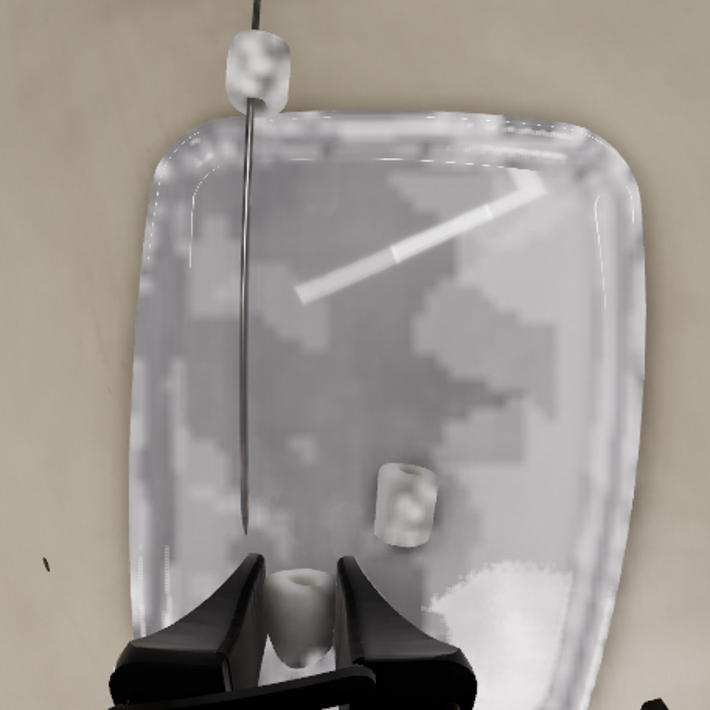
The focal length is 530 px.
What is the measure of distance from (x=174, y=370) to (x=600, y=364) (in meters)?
0.164

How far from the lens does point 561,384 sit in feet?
0.604

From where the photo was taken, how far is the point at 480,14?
0.203 m

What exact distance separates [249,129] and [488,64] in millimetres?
117

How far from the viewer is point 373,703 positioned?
0.276ft

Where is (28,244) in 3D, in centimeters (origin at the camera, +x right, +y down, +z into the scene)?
(-15.7, -5.8, 22.2)

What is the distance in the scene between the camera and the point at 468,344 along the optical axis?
18.8 centimetres

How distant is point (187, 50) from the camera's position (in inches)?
8.60

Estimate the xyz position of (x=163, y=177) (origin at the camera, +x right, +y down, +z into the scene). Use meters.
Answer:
(-0.077, -0.074, 0.200)

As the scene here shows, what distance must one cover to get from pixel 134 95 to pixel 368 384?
178 mm

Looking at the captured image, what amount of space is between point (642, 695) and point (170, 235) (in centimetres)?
28.2

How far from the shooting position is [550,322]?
0.610 ft

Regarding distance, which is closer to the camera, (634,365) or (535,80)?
(634,365)

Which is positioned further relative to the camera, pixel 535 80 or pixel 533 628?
pixel 535 80

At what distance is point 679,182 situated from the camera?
189mm

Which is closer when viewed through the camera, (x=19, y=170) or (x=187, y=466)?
(x=187, y=466)

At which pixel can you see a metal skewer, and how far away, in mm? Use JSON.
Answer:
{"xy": [252, 107], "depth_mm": 150}

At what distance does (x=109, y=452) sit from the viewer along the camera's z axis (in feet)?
0.685
